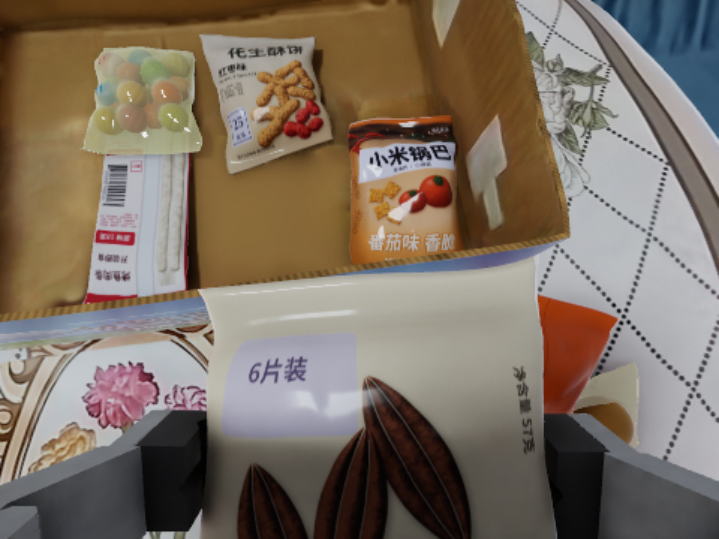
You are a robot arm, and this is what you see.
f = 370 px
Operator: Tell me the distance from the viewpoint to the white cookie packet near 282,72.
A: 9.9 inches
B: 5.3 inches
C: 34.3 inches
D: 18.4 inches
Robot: A
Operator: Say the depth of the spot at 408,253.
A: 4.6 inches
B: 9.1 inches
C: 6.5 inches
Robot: B
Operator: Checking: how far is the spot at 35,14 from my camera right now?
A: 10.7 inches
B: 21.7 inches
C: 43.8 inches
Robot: A
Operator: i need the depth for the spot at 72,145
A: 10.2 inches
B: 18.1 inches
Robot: A
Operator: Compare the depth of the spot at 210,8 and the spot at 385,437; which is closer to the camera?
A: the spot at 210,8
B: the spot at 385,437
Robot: B
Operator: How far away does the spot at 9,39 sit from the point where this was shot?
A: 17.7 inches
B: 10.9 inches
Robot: B
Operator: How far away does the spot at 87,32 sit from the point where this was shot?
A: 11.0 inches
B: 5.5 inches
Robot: A
